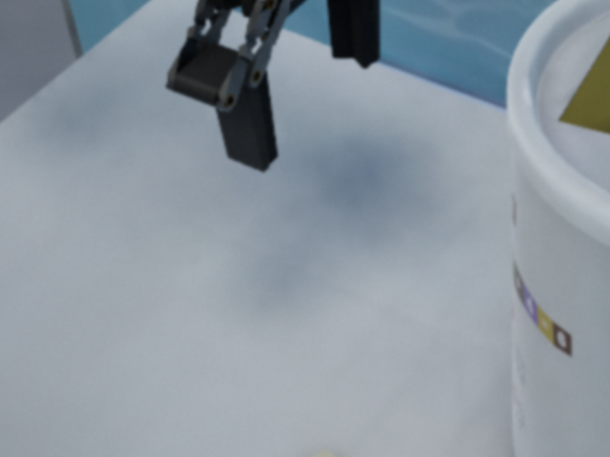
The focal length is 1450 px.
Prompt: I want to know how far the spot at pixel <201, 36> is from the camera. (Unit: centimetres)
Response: around 65.8 centimetres

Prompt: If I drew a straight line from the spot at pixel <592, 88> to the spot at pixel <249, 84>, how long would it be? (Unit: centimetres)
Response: around 15.2 centimetres

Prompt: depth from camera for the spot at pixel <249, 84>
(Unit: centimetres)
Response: around 65.2 centimetres

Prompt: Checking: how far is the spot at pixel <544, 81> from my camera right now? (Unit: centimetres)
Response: around 57.2 centimetres

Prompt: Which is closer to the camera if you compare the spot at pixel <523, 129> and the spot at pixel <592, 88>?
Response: the spot at pixel <523, 129>

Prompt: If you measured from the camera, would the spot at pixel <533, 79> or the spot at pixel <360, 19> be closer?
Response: the spot at pixel <533, 79>

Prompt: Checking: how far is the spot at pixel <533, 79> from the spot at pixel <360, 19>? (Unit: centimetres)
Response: around 18.3 centimetres

